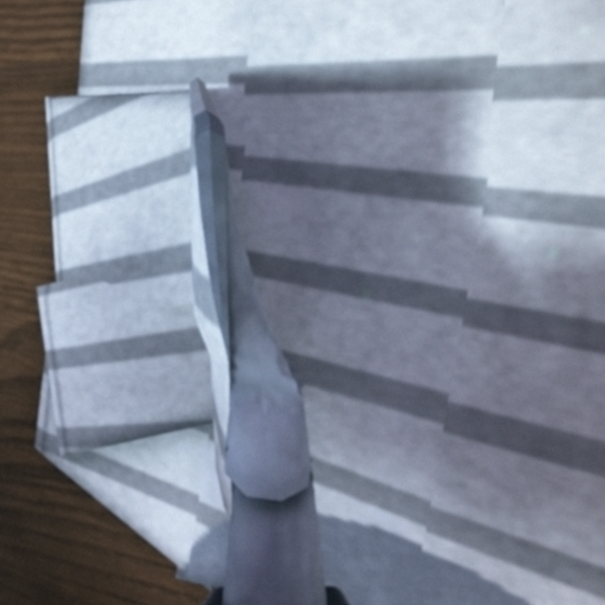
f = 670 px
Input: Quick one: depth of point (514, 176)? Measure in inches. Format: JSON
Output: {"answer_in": 6.0}
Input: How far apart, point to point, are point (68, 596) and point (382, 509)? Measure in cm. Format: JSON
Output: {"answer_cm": 13.7}
